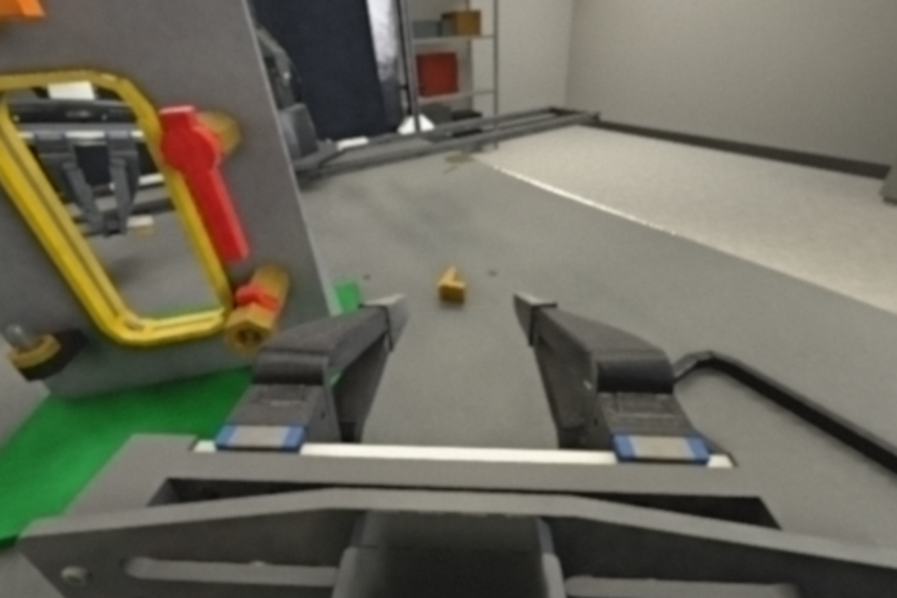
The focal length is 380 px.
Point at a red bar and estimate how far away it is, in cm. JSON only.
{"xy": [181, 127], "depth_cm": 15.1}
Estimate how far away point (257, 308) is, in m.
0.193
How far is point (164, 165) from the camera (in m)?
0.182
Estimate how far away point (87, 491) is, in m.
0.076
